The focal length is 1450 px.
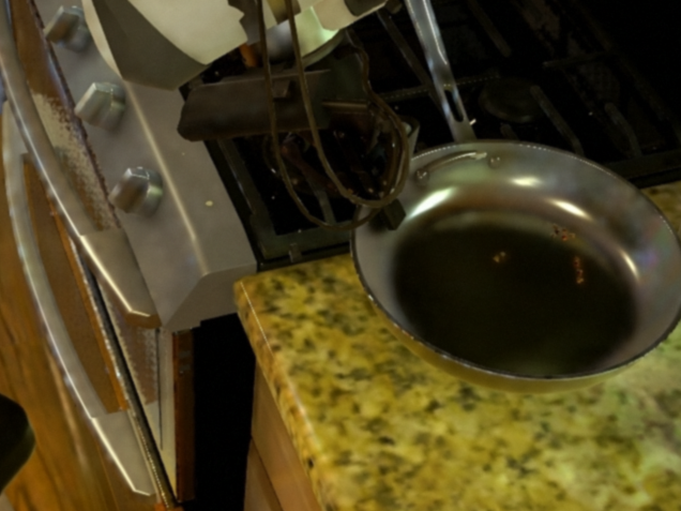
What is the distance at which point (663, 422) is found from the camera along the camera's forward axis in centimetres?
121.9

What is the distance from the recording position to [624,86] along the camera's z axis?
1.509m

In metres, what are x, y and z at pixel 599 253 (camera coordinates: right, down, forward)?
(0.216, -0.002, 1.214)

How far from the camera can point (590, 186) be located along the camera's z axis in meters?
1.231

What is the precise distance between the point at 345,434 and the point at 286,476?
142mm

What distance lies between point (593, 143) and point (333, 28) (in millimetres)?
500

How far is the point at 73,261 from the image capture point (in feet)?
5.862

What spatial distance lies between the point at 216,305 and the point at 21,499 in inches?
38.90

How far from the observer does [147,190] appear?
4.352 feet

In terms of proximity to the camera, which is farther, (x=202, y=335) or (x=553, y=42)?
(x=553, y=42)

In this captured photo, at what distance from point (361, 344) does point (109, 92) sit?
0.370m

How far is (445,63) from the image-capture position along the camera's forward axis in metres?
1.274

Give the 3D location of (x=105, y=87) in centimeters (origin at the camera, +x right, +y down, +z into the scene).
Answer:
(-22.8, -16.3, 140.6)

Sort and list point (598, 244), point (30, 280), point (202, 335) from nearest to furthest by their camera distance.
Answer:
point (598, 244) → point (202, 335) → point (30, 280)

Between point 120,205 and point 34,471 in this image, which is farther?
point 34,471

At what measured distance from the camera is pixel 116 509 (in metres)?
2.042

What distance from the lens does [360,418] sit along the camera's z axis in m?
1.195
